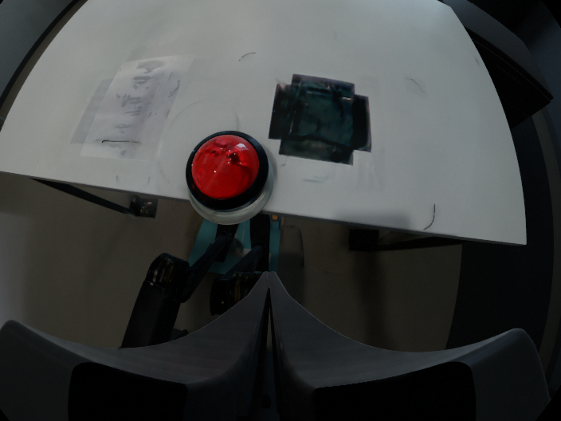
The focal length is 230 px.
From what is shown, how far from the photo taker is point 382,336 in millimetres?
949

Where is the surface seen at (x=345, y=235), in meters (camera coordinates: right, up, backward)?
(0.297, -0.115, -1.038)

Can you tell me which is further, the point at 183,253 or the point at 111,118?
the point at 183,253

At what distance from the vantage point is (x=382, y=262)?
101.8cm

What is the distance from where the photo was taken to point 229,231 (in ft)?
3.159

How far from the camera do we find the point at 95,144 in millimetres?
308

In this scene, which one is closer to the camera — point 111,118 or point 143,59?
point 111,118

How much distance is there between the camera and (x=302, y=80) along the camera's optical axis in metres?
0.337

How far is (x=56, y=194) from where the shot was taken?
3.365ft

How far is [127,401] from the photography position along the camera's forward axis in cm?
1.5

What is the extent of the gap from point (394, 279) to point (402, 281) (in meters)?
0.045

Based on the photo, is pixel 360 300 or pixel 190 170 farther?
pixel 360 300

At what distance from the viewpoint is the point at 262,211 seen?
0.999ft

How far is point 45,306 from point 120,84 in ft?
5.315

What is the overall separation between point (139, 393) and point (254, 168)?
0.814ft

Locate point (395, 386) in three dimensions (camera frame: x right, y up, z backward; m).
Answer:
(0.015, -0.023, -0.022)

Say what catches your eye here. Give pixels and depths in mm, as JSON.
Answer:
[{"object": "red button", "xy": [232, 168], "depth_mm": 240}]

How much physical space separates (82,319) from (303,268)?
4.237 feet
